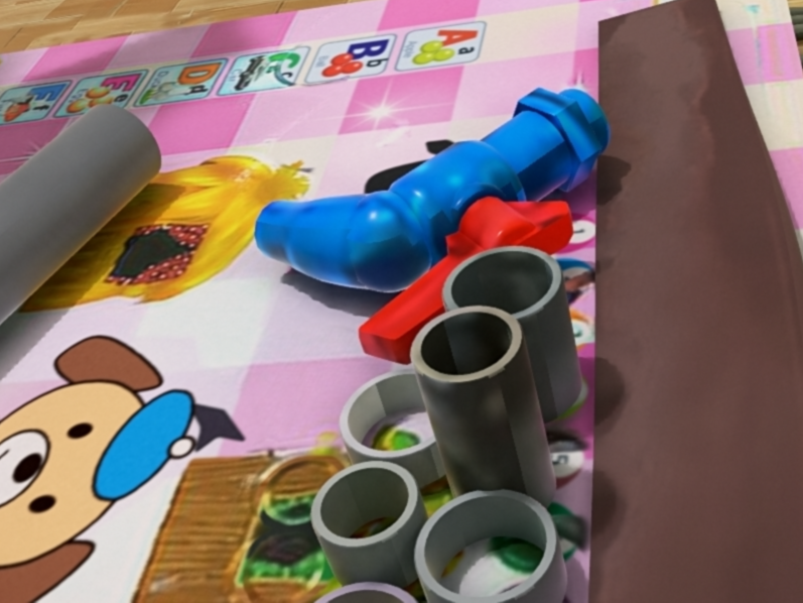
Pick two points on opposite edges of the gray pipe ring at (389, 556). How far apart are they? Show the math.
Physical span ≈ 2.7 cm
Opposite edges: (366, 581), (372, 460)
Span in pixels = √((372 − 366)² + (581 − 460)²) = 121 px
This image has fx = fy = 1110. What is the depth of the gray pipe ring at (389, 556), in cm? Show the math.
Depth = focal length × physical span / span in pixels = 1110 × 2.7 / 121 = 24.8 cm
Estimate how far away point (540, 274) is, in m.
0.270
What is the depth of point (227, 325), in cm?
33.2
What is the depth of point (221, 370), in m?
0.316
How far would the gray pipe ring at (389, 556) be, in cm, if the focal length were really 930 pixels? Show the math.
Depth = focal length × physical span / span in pixels = 930 × 2.7 / 121 = 20.8 cm
